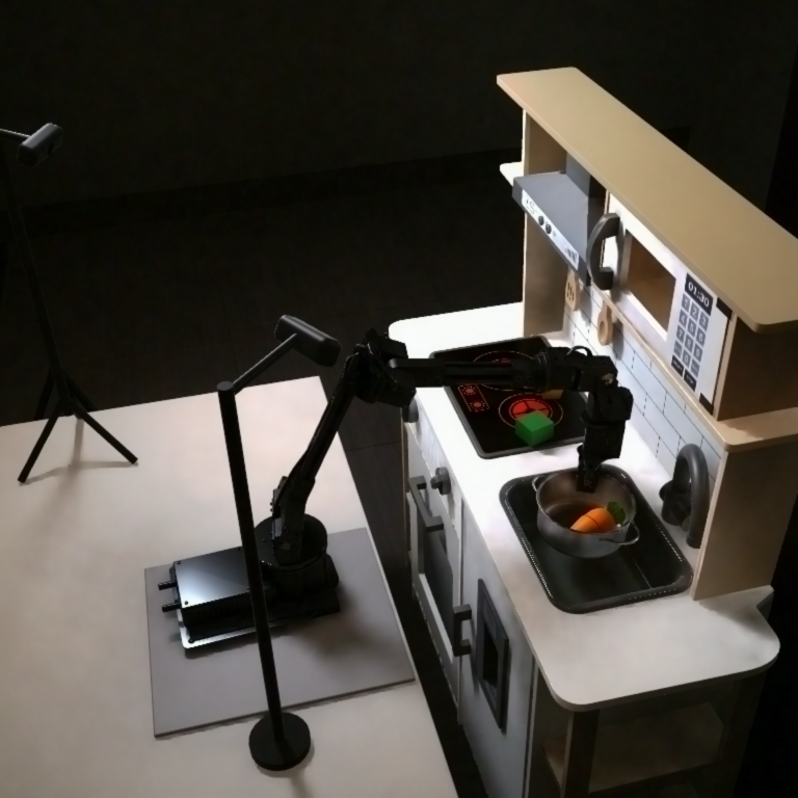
Any idea how wide the green block at x=536, y=426 is? Tell me briefly. -> The width of the green block at x=536, y=426 is 2.1 in.
